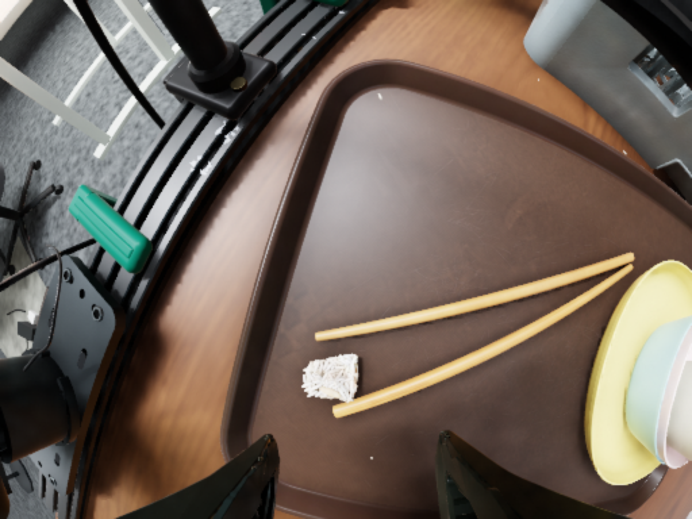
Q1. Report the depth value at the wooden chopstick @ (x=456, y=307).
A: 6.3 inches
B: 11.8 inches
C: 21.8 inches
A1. A

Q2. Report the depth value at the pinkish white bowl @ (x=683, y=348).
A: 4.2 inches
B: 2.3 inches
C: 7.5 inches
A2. A

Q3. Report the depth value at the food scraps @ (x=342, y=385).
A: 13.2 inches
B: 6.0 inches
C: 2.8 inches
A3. B

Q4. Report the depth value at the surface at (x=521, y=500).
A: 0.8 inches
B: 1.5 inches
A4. B

